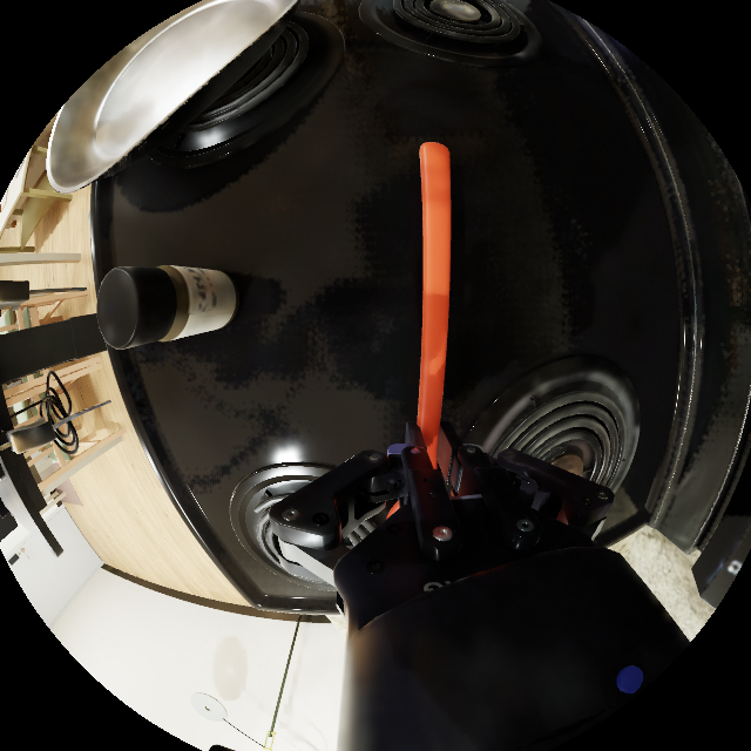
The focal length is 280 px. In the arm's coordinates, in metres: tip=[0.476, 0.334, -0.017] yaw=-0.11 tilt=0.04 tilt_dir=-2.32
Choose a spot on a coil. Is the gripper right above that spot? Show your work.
Coil: at (570, 461)
Spot straight below the gripper: (421, 417)
Error right in the image ~ 0.134 m
Error up in the image ~ -0.036 m
Image right, in the arm's axes = (cos(yaw), sin(yaw)) = (cos(-0.11), sin(-0.11)) = (0.994, -0.110)
Image up, in the arm's axes = (-sin(yaw), cos(yaw)) = (0.110, 0.994)
Move = error right * image right + error up * image up = 0.134 * (0.994, -0.110) + (-0.036) * (0.110, 0.994) = (0.129, -0.051) m
New position = tip + move = (0.476, 0.334) + (0.129, -0.051) = (0.605, 0.283) m
Distance to move = sqrt(0.129**2 + (-0.051)**2) = 0.139 m
Lined up (within 0.02 m)? 0.139 >= 0.02, so no
